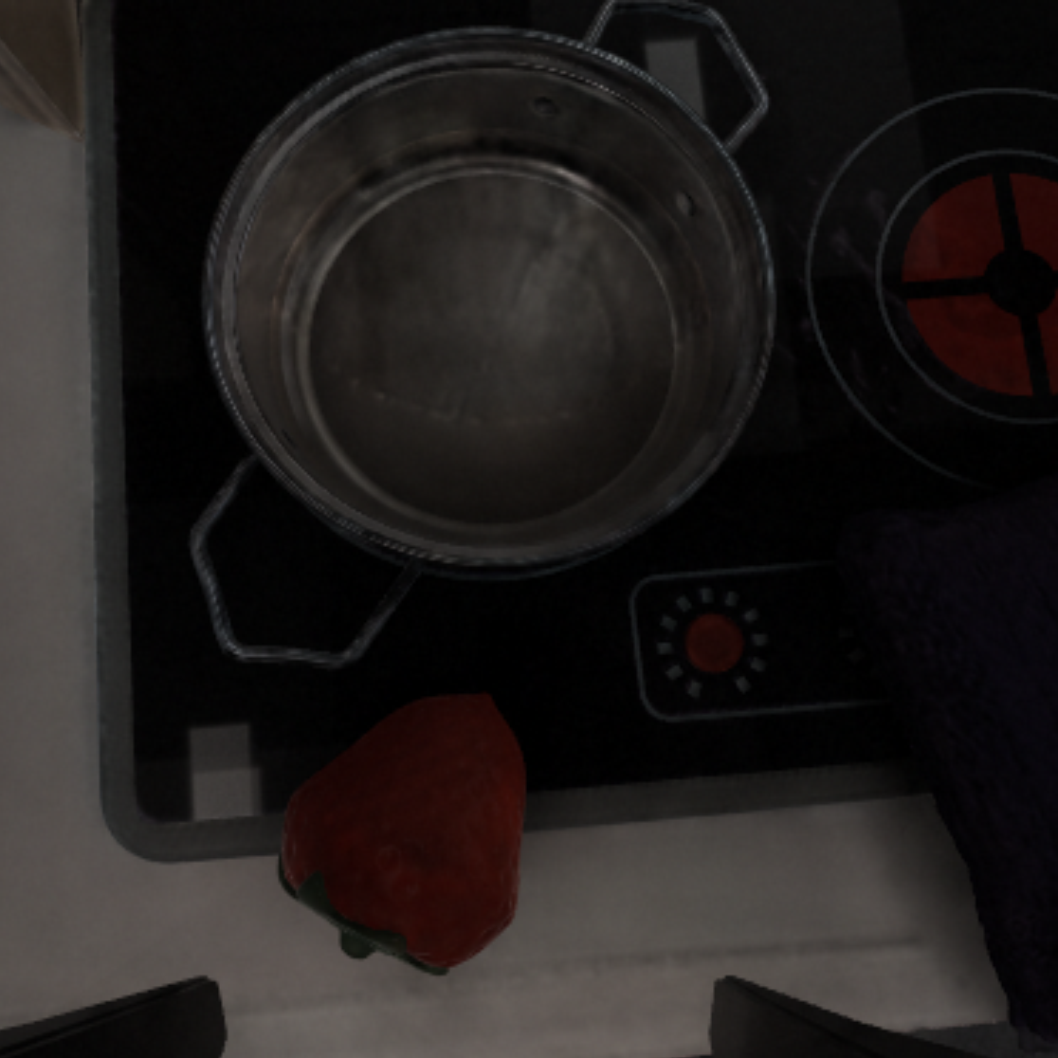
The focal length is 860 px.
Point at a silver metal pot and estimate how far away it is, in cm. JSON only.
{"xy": [556, 217], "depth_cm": 18.3}
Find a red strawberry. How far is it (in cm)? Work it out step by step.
Position in the image: (433, 769)
Edge pixels: (327, 919), (522, 762)
Size in pixels = sqrt((522 - 327)**2 + (919 - 762)**2) = 250 px
True size ~ 3.9 cm
Distance = focal length * true size / size in pixels = 860 * 3.9 / 250 = 13.4 cm
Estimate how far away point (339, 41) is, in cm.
18.9
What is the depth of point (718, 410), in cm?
15.2
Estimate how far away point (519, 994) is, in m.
0.167
